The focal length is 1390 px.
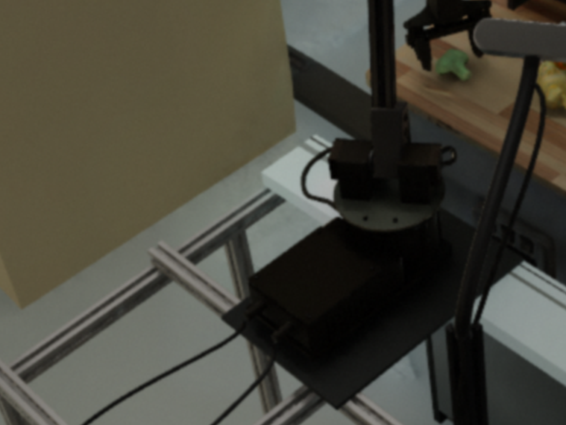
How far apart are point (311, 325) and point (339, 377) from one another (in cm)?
5.8

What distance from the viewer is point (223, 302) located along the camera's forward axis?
4.486ft

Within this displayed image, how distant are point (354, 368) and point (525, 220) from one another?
1.205 feet

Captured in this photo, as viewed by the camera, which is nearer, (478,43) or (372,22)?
(478,43)

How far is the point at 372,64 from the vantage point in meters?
1.24

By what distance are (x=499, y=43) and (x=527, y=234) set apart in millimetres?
524

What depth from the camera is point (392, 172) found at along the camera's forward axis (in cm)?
127.5

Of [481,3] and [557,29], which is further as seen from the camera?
[481,3]

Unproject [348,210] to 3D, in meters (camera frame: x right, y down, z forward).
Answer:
(0.061, -0.002, 1.299)

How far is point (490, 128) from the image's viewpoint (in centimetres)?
151.8

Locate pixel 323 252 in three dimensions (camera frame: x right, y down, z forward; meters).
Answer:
(0.039, 0.038, 1.311)

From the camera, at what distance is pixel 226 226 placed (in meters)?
1.48

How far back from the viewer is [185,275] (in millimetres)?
1402

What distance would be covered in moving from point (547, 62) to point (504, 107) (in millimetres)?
68

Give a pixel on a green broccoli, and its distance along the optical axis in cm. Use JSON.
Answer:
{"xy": [443, 64], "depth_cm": 157.7}

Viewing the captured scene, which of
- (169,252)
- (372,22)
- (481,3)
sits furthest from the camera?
(481,3)

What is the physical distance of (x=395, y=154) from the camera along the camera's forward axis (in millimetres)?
1266

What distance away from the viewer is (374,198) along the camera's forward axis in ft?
4.28
